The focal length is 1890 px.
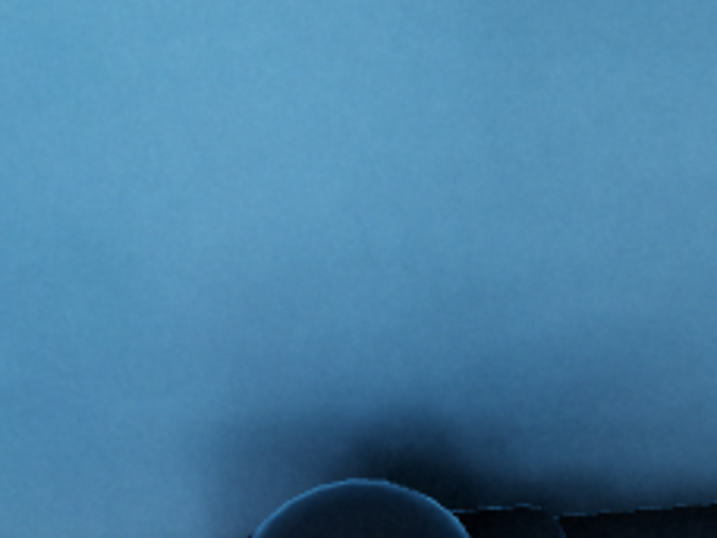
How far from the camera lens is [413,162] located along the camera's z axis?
12.7 centimetres

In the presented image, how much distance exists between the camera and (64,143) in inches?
5.02

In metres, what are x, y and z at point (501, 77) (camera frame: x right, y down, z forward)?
(0.009, -0.012, 0.122)

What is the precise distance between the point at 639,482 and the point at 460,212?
31mm

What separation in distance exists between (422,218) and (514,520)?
0.099ft

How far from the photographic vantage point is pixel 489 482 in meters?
0.148

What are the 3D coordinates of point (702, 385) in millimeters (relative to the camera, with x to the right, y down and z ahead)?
(26, 9, 140)

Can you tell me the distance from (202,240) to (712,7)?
1.54 inches

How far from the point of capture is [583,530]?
0.149 meters

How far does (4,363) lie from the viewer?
14.2 centimetres

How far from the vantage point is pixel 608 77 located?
0.397 feet

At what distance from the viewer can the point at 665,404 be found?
14.1cm

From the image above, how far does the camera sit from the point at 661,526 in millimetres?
147

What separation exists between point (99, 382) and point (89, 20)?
0.108 feet

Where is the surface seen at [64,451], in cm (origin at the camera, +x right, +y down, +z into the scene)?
(-2.3, 1.4, 14.8)

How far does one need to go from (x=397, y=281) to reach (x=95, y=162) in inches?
0.89

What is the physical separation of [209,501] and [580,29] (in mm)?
54

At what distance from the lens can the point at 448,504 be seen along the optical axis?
150mm
